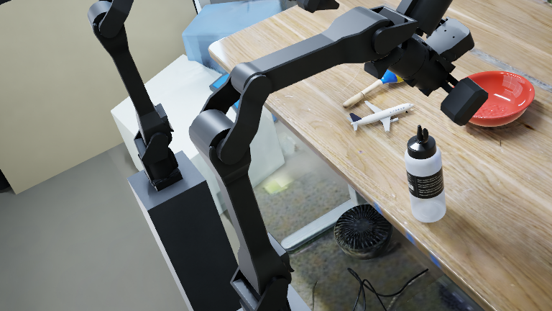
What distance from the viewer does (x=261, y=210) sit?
264.7 cm

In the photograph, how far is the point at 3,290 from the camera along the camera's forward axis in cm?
262.1

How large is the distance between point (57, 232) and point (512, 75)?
6.740ft

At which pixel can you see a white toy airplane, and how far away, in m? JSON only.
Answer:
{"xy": [386, 116], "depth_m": 1.458}

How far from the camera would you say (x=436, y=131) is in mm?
1404

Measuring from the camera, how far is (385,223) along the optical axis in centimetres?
237.0

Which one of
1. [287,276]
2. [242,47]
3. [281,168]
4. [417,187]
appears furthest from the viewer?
[281,168]

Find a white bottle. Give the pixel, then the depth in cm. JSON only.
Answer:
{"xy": [429, 193], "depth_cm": 116.2}

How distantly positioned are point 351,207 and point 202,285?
3.336 ft

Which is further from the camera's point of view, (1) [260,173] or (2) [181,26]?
(2) [181,26]

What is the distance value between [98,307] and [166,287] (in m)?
0.256

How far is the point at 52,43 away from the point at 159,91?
48.7 centimetres

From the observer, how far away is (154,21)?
3.028 m

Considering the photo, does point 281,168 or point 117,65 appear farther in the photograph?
point 281,168

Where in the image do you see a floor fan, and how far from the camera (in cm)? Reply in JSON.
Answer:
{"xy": [356, 224], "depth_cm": 235.4}

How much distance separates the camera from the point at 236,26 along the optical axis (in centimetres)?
291.4

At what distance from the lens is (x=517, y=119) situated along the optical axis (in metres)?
1.377

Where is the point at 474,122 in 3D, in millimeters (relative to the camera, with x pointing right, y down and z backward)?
(394, -67, -1349)

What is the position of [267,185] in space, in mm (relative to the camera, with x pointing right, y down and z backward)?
(-37, 121, -2758)

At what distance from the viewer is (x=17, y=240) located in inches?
111.87
